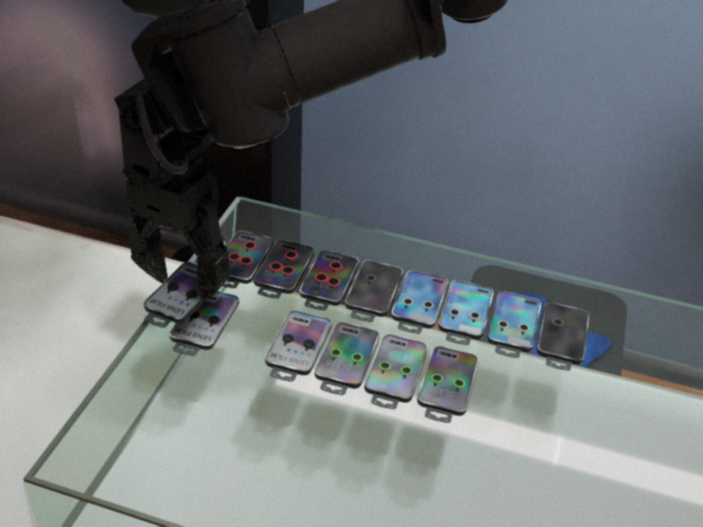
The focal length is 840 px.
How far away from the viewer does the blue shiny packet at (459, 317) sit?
Roughly 102.1 cm
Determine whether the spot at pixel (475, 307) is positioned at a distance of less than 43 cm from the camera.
No
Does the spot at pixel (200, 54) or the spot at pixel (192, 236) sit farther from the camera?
The spot at pixel (192, 236)
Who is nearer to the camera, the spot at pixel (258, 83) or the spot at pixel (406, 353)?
The spot at pixel (258, 83)
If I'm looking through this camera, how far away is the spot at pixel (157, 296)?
Roughly 96.9 cm
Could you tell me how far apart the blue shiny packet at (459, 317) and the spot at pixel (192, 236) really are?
Roughly 34.0 cm
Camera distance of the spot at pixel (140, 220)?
Roughly 92.8 cm
